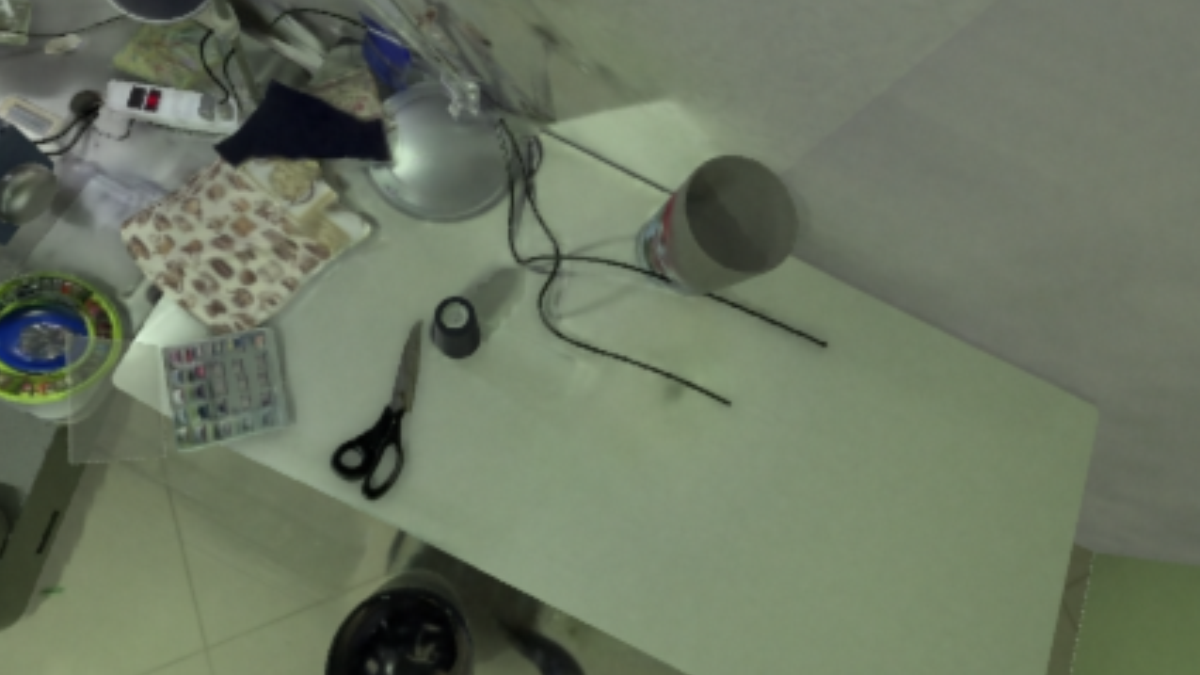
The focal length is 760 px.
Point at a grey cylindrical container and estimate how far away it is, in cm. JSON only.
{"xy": [738, 201], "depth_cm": 98.0}
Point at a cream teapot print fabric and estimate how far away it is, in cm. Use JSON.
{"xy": [196, 249], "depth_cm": 89.3}
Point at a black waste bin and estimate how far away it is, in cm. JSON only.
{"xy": [424, 639], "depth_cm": 130.2}
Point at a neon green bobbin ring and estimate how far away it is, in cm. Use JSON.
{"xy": [29, 391], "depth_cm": 86.2}
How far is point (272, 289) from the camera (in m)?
0.904
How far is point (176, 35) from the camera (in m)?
1.013
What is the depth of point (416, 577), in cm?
141.4
